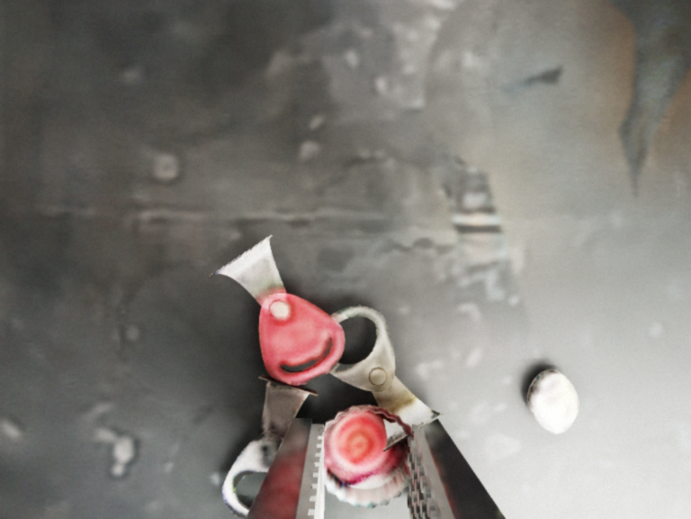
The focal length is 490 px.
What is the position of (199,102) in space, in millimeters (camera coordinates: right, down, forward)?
(-35, -37, 117)

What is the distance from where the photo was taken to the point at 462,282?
0.397ft

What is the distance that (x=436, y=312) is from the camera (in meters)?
0.121

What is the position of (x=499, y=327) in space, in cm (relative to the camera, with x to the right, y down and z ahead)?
(3.8, 1.7, 12.2)

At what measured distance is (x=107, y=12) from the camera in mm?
115

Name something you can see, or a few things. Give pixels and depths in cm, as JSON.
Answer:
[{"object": "small white bead", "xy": [554, 391], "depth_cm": 11.9}]

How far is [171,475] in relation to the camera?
124 millimetres

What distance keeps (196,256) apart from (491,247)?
7.2 cm

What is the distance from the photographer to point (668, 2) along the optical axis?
0.116 m

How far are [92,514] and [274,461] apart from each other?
0.061 m

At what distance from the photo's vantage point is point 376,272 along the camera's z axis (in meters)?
0.121

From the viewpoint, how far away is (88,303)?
12.1 cm

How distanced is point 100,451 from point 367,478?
0.222 ft

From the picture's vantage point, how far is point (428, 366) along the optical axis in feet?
0.402

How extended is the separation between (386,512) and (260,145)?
0.097 m
